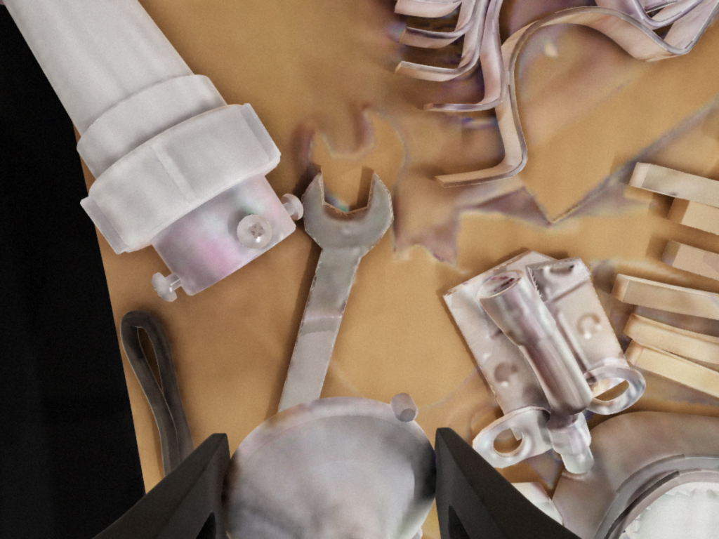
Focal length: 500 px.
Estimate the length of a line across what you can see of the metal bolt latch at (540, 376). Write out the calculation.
Physical size ≈ 6.6 cm
Edge pixels: (487, 270), (587, 471)
Size in pixels = √((587 - 487)² + (471 - 270)²) = 225 px
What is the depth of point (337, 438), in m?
0.09
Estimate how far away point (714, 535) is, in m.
0.14
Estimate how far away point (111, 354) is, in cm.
34.1
